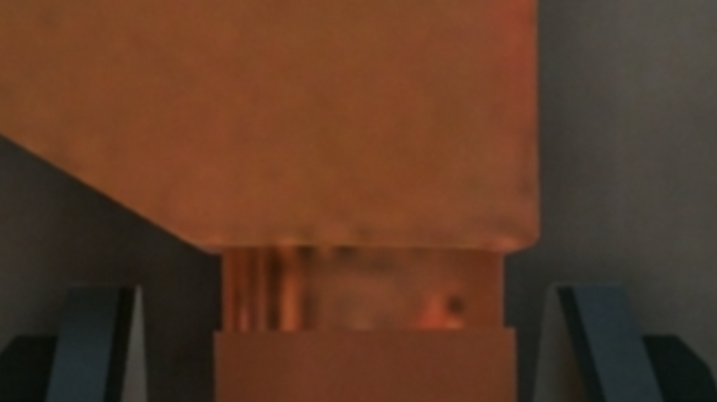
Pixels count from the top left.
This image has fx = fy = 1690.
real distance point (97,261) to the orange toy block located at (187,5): 4 cm
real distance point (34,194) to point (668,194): 7 cm
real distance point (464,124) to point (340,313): 2 cm
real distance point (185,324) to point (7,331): 2 cm
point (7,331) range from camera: 18 cm
